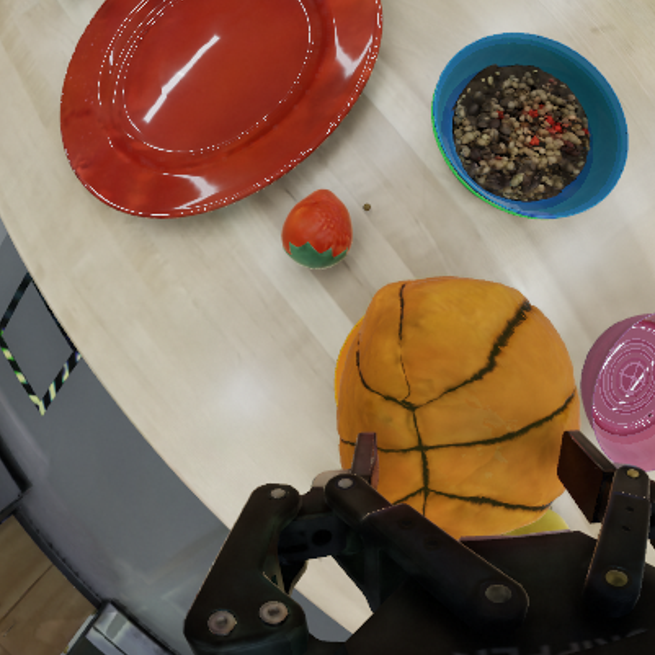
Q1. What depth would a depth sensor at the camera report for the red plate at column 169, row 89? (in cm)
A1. About 27.0 centimeters.

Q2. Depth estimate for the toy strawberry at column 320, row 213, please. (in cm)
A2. About 23.3 centimeters.

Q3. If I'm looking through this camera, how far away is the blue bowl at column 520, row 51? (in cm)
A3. About 19.9 centimeters.

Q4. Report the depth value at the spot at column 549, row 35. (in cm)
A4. About 22.4 centimeters.

